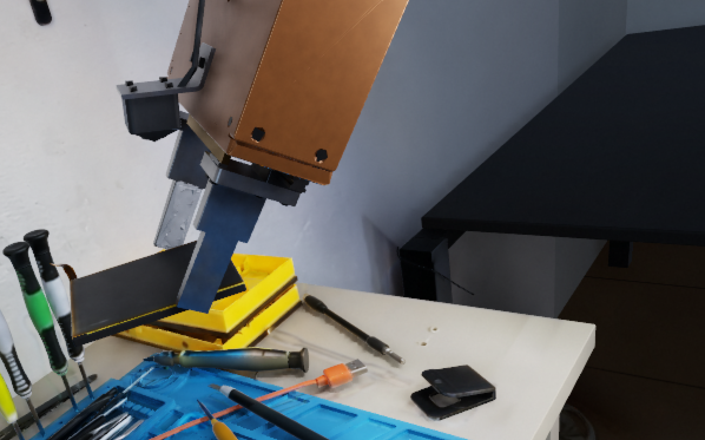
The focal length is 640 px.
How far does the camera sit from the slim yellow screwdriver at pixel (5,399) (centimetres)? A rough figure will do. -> 37 centimetres
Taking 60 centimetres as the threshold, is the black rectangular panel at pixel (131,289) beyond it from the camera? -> no
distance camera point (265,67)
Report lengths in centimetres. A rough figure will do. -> 23 centimetres
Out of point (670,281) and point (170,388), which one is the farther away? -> point (670,281)
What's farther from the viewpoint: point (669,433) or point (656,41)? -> point (656,41)
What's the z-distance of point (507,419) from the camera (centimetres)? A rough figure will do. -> 39 centimetres
